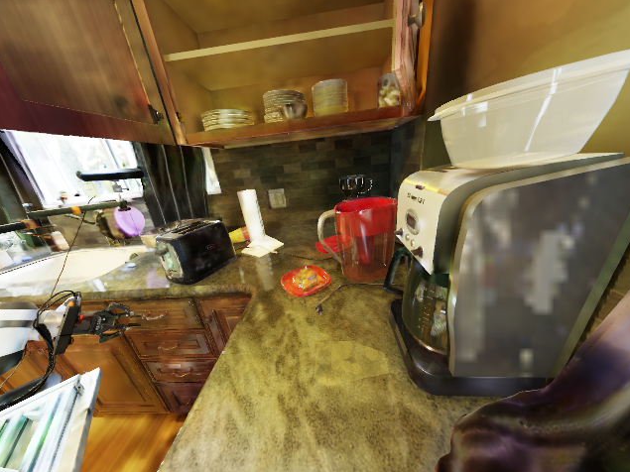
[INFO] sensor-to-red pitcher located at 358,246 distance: 23 in
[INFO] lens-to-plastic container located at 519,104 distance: 8 in
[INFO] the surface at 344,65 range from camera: 35 in
